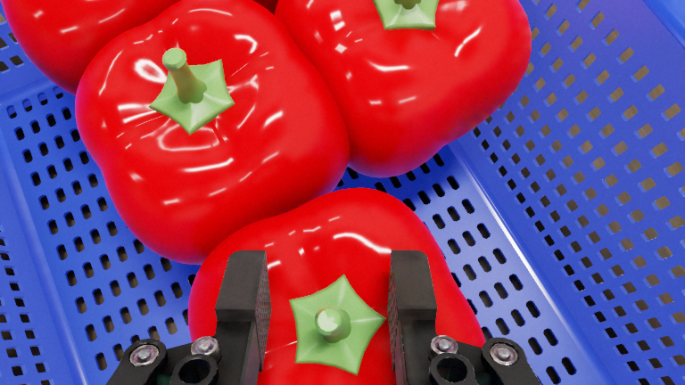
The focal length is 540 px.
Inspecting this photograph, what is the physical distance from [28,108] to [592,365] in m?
0.273

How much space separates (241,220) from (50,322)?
0.113 meters

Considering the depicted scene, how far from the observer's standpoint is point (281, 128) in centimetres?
14.2

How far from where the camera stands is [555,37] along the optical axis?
0.175 metres

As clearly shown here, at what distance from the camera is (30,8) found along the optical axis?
160 mm

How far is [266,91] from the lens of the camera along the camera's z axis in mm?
145

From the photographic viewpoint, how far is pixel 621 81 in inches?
6.29

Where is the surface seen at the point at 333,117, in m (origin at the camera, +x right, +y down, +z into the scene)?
(-0.003, -0.021, 0.152)

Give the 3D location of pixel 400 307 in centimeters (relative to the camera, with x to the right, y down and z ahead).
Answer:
(1.1, 2.2, 10.3)

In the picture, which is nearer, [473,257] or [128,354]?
[128,354]

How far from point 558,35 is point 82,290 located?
203mm

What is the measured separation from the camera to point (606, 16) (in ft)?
0.514

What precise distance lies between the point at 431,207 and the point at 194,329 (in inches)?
4.93

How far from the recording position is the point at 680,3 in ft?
0.467

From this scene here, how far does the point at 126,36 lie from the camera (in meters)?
0.154

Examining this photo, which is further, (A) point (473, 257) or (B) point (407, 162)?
(A) point (473, 257)

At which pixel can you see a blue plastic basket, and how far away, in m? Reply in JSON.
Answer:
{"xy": [517, 243], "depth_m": 0.224}

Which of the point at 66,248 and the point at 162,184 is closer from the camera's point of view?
the point at 162,184
